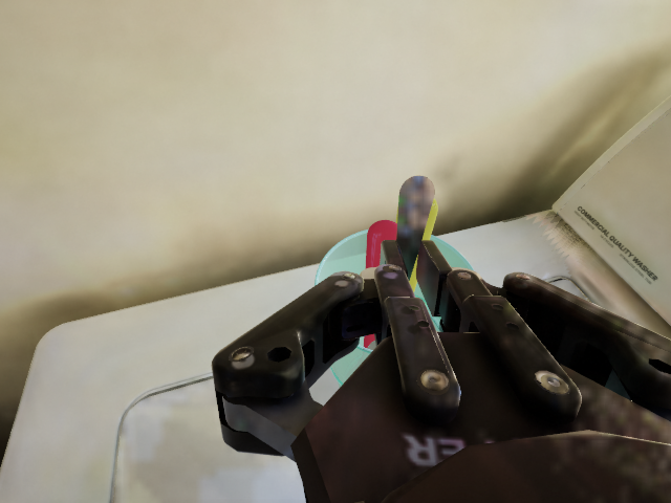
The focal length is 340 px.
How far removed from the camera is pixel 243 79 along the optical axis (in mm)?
256

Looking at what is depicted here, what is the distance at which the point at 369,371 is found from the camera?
83 millimetres

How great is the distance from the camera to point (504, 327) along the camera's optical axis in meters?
0.088

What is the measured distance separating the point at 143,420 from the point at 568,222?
0.451 meters

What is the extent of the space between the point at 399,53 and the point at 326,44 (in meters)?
0.062

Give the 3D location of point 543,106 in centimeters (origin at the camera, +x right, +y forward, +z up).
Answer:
(22.2, 35.1, 15.5)

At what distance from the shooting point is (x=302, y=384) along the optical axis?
8.5 cm

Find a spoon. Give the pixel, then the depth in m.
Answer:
[416, 213], 0.154 m

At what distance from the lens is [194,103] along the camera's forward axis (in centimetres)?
26.0

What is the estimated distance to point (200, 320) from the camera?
1.060 ft

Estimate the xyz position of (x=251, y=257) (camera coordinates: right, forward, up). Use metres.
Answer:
(-0.100, 0.405, -0.007)

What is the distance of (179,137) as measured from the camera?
0.277 metres

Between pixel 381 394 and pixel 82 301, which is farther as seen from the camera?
pixel 82 301

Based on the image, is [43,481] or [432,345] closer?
[432,345]

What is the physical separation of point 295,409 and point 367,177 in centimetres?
30.7

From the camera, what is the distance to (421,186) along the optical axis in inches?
5.75

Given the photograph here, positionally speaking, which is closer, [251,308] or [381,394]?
[381,394]

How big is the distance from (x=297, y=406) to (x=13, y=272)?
39.1 centimetres
